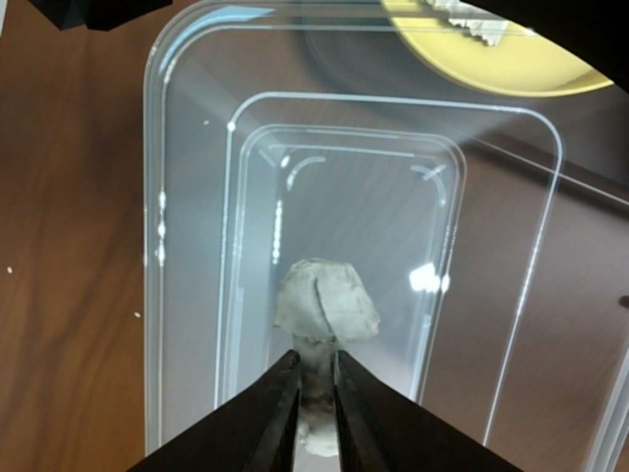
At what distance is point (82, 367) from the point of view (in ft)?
0.70

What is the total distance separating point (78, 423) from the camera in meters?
0.22

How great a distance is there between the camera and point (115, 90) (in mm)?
173

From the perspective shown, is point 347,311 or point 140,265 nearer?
point 347,311

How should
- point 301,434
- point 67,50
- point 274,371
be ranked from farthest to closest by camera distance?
point 67,50
point 301,434
point 274,371

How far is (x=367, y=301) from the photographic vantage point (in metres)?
0.08

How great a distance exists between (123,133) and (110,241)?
8.4 cm

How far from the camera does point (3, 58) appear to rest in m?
0.18

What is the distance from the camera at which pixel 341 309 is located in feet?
0.26

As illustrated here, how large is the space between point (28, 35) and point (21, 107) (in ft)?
0.17

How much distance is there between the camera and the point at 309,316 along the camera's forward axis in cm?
8.0

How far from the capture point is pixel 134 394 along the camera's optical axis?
0.21m

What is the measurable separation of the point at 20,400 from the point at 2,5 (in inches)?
12.89

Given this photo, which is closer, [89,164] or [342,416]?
[342,416]

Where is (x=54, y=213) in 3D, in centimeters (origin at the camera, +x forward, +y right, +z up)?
(19.3, -20.8, 1.8)

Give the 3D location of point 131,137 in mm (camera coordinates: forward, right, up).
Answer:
(176, -134, 72)

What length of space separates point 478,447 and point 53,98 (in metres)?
0.29
